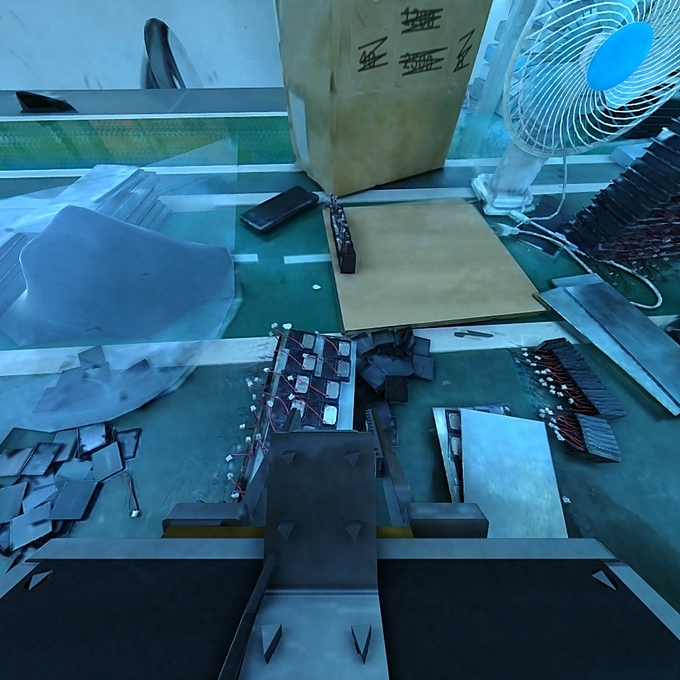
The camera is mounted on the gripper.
Tell me if the black phone near (277, 208) is nearer to the camera than 100 centimeters. Format: JSON -> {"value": true}
Tell me if the brown cardboard sheet near (437, 249) is nearer to the camera than 33 centimeters. Format: JSON -> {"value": false}
Tell me if the long grey plate near (601, 305) is nearer to the camera than 20 centimeters. Format: JSON -> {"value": false}
